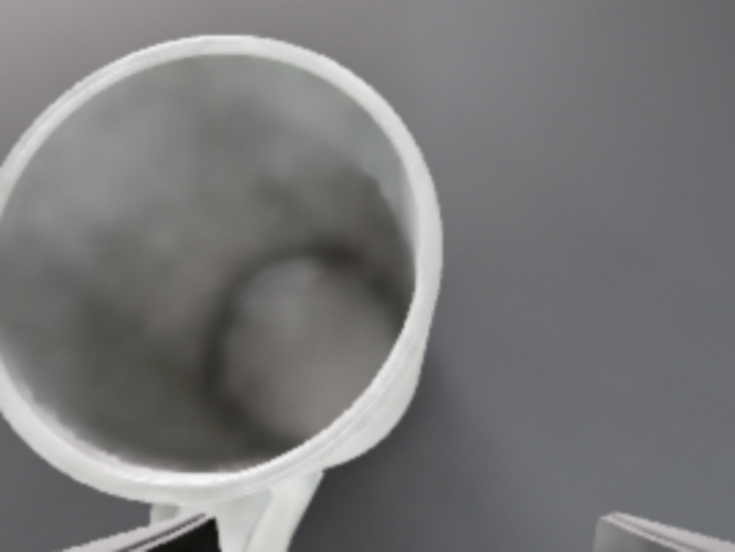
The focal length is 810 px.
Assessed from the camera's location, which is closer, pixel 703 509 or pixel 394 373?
pixel 394 373

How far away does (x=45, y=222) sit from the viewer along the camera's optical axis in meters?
0.164

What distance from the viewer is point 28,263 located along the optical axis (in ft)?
0.526

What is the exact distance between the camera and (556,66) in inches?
11.04

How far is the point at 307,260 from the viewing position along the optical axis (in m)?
0.264

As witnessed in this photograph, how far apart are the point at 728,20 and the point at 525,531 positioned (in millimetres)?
188

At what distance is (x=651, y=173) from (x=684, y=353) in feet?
0.198

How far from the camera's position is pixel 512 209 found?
270 millimetres

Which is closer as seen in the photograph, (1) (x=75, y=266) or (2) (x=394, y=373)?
(2) (x=394, y=373)

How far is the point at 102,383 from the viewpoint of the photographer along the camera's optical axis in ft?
0.588

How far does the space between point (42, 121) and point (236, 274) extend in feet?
0.367

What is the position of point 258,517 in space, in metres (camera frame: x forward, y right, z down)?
(0.160, -0.020, 0.045)

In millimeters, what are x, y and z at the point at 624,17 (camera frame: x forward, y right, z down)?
(283, 94, -94)

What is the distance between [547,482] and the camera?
24.9 centimetres

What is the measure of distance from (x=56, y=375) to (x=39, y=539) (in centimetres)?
12.2

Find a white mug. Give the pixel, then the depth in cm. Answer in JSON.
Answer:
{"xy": [157, 236], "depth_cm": 20.7}

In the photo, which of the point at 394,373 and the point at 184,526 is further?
the point at 394,373

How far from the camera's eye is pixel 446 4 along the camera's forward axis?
0.954 ft
